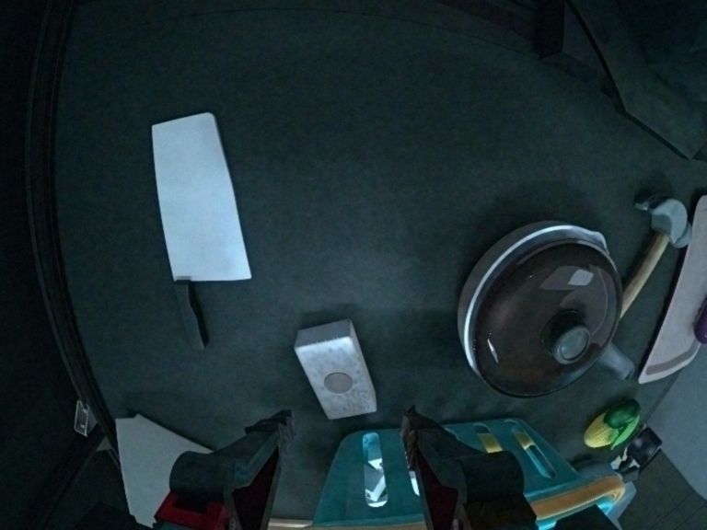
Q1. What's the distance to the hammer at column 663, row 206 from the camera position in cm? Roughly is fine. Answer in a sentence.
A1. The range from the camera to the hammer at column 663, row 206 is 14 centimetres.

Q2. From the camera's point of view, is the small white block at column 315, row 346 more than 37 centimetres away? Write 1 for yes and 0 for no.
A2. 0

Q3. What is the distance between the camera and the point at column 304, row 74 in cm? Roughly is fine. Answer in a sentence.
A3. Measured from the camera, the point at column 304, row 74 is 15 centimetres away.

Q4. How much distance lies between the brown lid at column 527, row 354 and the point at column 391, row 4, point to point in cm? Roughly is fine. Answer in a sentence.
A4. The estimated distance from the point at column 391, row 4 to the brown lid at column 527, row 354 is 22 centimetres.

